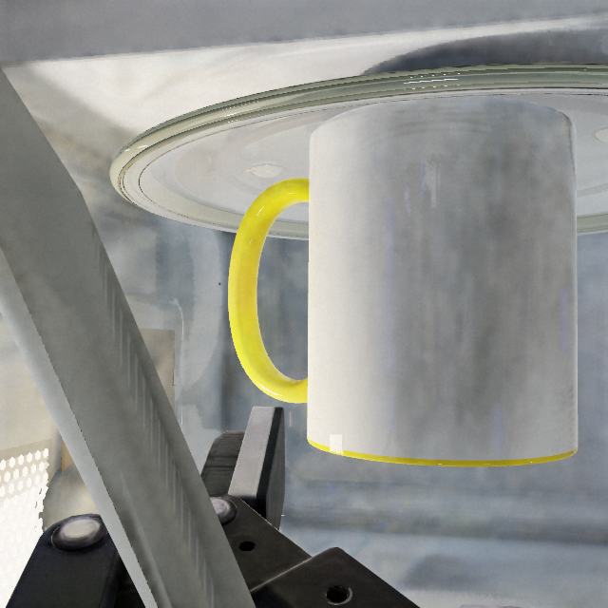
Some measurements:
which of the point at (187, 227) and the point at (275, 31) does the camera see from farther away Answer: point at (187, 227)
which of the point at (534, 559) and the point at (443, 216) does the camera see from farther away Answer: point at (534, 559)
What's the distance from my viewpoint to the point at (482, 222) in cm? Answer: 18.5
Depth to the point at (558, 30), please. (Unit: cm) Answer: 17.7
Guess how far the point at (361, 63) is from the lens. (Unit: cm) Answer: 19.8
